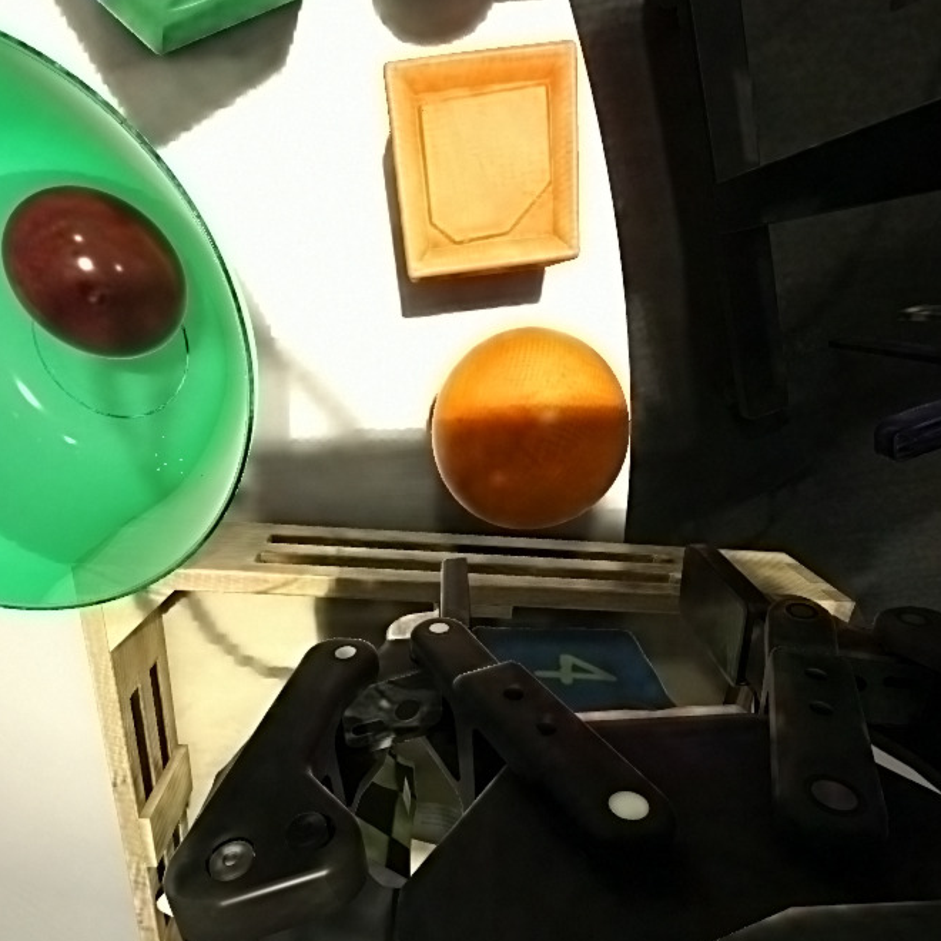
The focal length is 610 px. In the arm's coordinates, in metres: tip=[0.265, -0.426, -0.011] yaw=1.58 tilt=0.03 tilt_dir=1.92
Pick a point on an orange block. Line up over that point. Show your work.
Orange block: at (492, 151)
Spot straight below the gripper: (541, 519)
Gap right in the image ≈ -0.014 m
Gap up in the image ≈ 0.112 m
Image right, in the arm's axes = (cos(yaw), sin(yaw)) = (cos(1.58), sin(1.58)) = (-0.009, 1.000)
Image up, in the arm's axes = (-sin(yaw), cos(yaw)) = (-1.000, -0.009)
Move = gap right × image right + gap up × image up = -0.014 × (-0.009, 1.000) + 0.112 × (-1.000, -0.009) = (-0.112, -0.015) m
New position = tip + move = (0.265, -0.426) + (-0.112, -0.015) = (0.153, -0.441) m
Length of the move = √((-0.112)² + (-0.015)²) = 0.113 m
Already lined up (within 0.02 m)? 0.113 ≥ 0.02, so no
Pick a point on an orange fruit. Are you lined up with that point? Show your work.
Orange fruit: at (532, 456)
Spot straight below the gripper: (541, 519)
Gap right in the image ≈ -0.006 m
Gap up in the image ≈ 0.026 m
Image right, in the arm's axes = (cos(yaw), sin(yaw)) = (cos(1.58), sin(1.58)) = (-0.009, 1.000)
Image up, in the arm's axes = (-sin(yaw), cos(yaw)) = (-1.000, -0.009)
Move = gap right × image right + gap up × image up = -0.006 × (-0.009, 1.000) + 0.026 × (-1.000, -0.009) = (-0.026, -0.006) m
New position = tip + move = (0.265, -0.426) + (-0.026, -0.006) = (0.239, -0.432) m
Length of the move = √((-0.026)² + (-0.006)²) = 0.027 m
Lined up (within 0.02 m)? 0.027 ≥ 0.02, so no
